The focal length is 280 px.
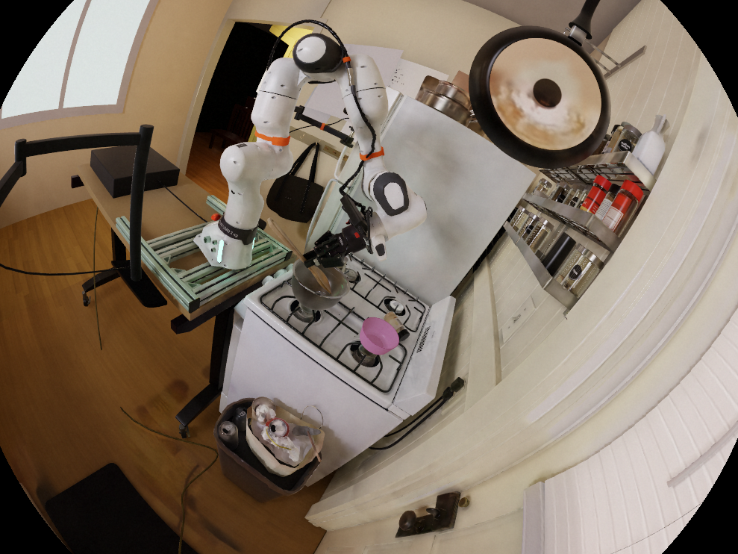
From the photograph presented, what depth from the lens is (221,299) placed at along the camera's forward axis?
768mm

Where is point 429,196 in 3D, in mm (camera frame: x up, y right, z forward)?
(339, 256, 1127)

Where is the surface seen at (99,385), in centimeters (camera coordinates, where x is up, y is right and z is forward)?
(-57.0, -141.4, 88.9)

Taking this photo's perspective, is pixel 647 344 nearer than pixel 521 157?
Yes

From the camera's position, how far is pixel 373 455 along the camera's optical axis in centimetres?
92.7

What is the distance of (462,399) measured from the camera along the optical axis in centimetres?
61.4

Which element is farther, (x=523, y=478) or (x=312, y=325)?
(x=312, y=325)

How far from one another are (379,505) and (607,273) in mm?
807

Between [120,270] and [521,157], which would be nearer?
[521,157]

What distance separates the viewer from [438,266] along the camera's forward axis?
4.000ft

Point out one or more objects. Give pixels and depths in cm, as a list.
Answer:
- black tote bag [302,202]: 217.3 cm
- glass jar [577,278]: 36.8 cm
- red capped spice shaker [623,204]: 30.3 cm
- frying pan [522,104]: 33.0 cm
- herb jar [631,141]: 28.6 cm

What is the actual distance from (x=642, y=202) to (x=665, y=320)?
7.88 inches

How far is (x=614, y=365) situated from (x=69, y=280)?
261.6cm

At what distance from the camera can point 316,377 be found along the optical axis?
29.10 inches

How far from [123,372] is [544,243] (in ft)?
6.471

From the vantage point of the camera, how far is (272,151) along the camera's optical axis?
0.665 metres

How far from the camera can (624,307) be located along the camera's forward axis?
0.265 meters

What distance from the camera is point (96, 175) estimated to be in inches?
31.91
